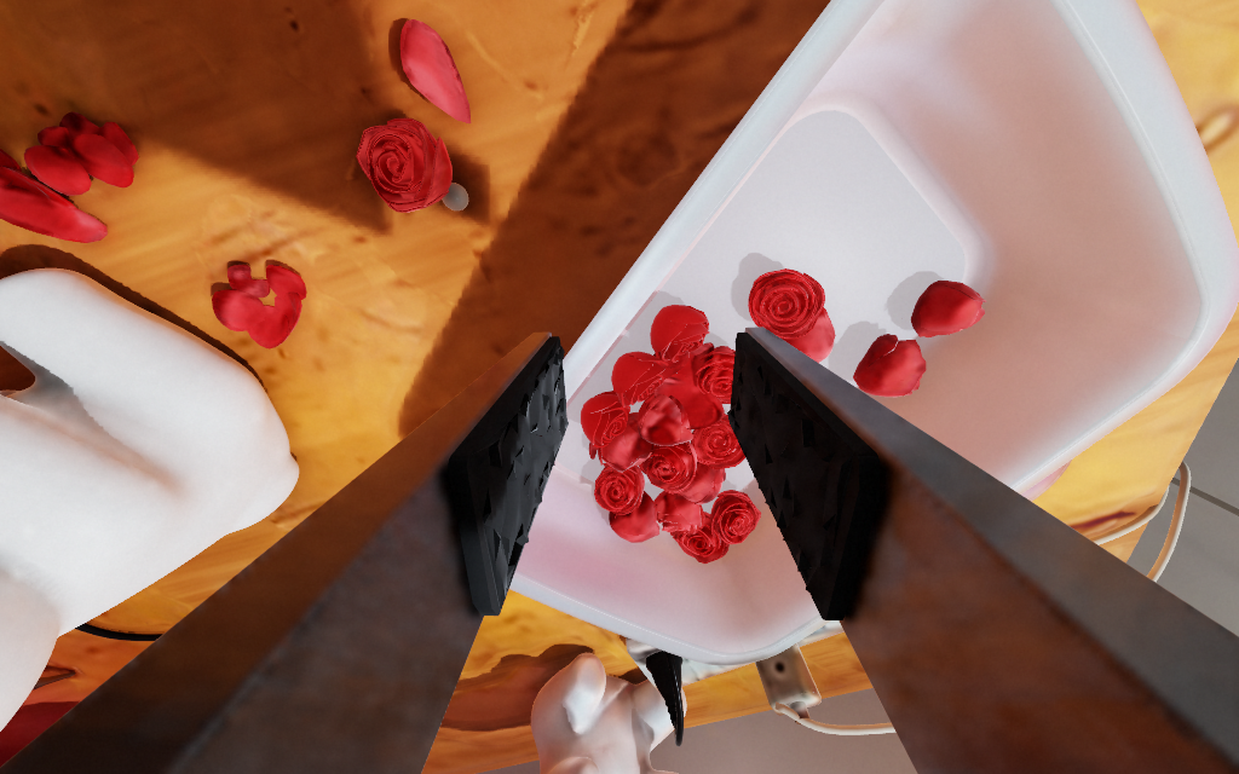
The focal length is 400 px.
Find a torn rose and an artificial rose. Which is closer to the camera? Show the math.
Torn rose: at (59, 168), depth ≈ 14.7 cm
Artificial rose: at (668, 335), depth ≈ 18.1 cm
Comparison: 14.7 < 18.1
Answer: torn rose
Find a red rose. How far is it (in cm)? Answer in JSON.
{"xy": [615, 491], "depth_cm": 23.6}
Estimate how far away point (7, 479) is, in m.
0.123
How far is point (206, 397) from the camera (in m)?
0.174
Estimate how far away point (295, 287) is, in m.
0.184
